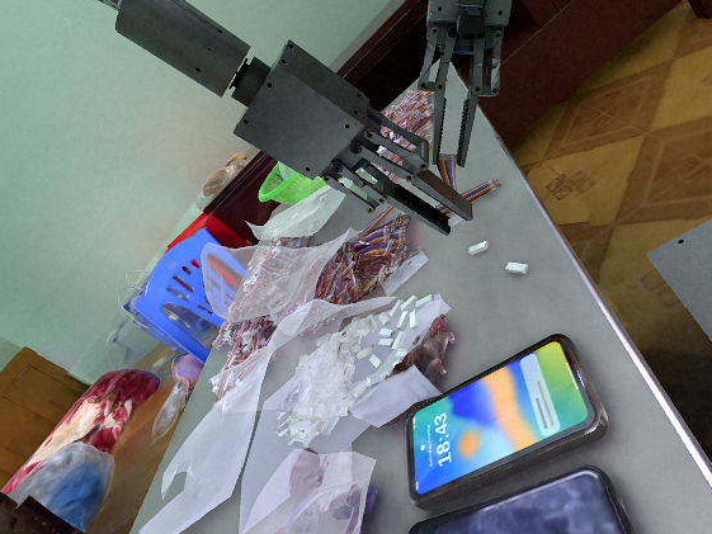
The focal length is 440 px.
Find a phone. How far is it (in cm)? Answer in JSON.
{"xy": [528, 424], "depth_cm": 28.1}
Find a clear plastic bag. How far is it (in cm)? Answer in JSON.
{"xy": [311, 208], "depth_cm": 80.1}
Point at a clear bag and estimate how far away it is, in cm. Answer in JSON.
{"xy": [255, 275], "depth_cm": 67.1}
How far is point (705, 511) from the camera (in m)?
0.20
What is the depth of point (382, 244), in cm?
59.7
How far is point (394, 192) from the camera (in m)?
0.42
